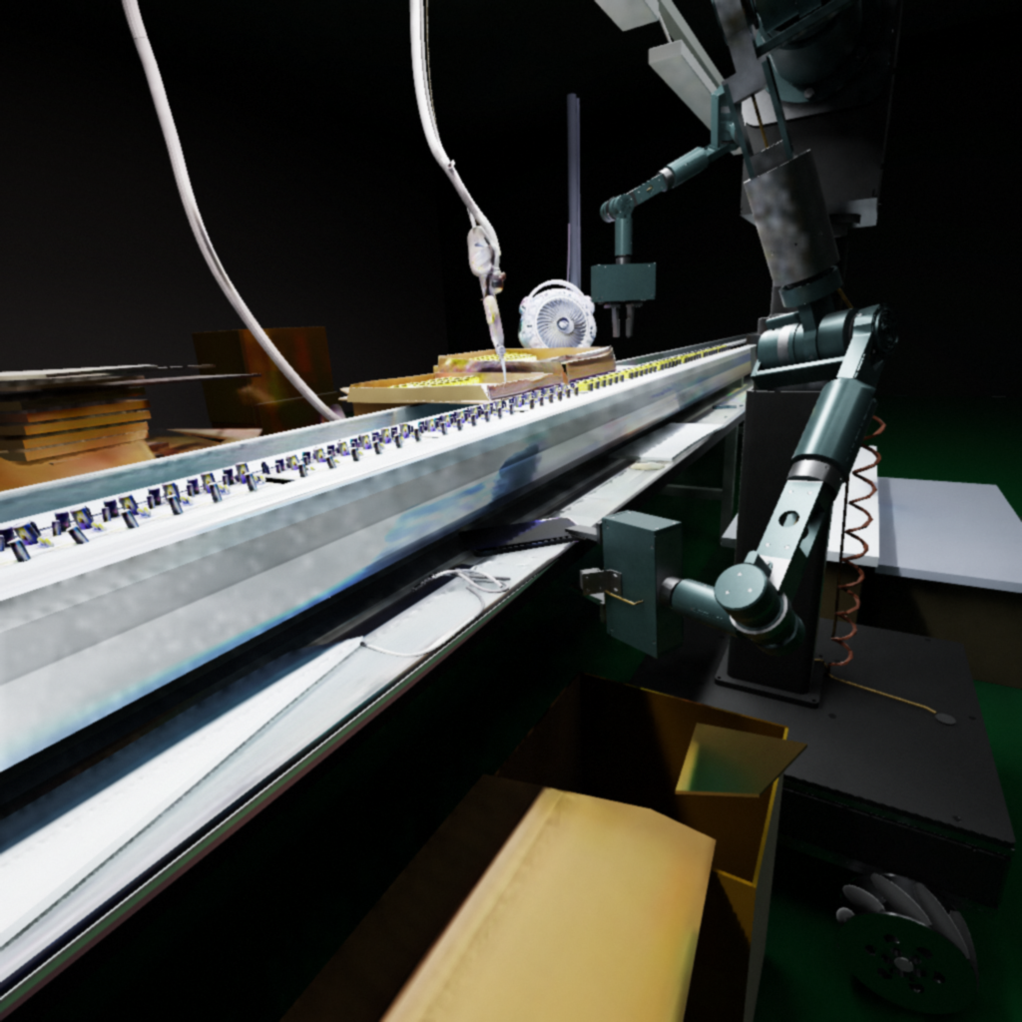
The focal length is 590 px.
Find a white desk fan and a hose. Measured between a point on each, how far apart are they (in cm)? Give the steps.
White desk fan: pixel (567, 313), depth ≈ 198.1 cm
Hose: pixel (150, 65), depth ≈ 97.6 cm
Offset across the image ≈ 79.3 cm
Depth offset = 198.1 - 97.6 = 100.5 cm
Distance = √(offset across the image² + depth offset²) = √(79.3² + 100.5²) = 128.0 cm
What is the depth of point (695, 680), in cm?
111.5
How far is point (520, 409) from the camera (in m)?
0.950
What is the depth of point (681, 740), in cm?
84.8
